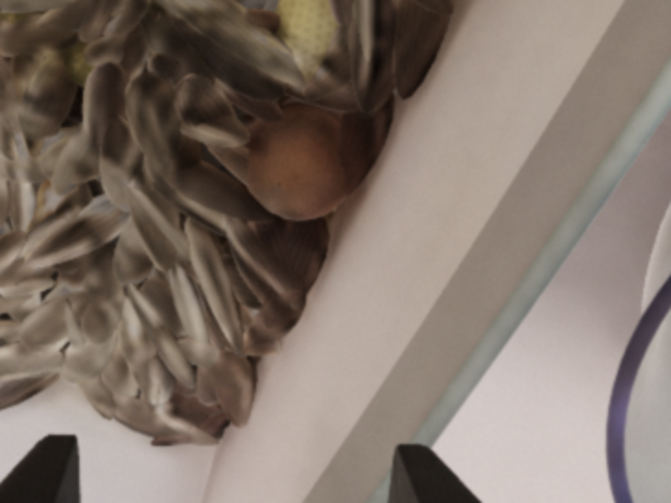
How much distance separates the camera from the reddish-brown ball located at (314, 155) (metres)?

approximately 0.206 m

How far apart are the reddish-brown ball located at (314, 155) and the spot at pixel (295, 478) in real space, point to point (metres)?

approximately 0.054 m

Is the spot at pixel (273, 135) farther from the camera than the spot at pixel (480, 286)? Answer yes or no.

yes

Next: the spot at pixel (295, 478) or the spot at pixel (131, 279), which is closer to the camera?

the spot at pixel (295, 478)

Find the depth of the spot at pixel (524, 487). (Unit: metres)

approximately 0.307 m

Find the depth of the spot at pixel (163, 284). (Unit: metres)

approximately 0.229 m

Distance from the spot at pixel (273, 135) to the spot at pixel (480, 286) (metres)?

approximately 0.084 m

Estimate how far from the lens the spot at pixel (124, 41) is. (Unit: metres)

approximately 0.200 m

